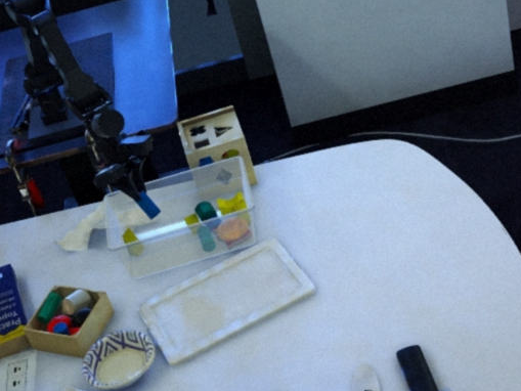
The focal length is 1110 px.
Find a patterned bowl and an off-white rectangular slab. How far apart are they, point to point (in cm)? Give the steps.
Patterned bowl: at (124, 351), depth ≈ 226.7 cm
Off-white rectangular slab: at (233, 289), depth ≈ 234.1 cm
Gap in the image plane ≈ 24.9 cm
Depth gap = 234.1 - 226.7 = 7.4 cm
Total distance = √(gap in the image plane² + depth gap²) = √(24.9² + 7.4²) = 26.0 cm
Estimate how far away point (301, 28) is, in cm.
370.6
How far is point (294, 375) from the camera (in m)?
2.117
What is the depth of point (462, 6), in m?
3.728
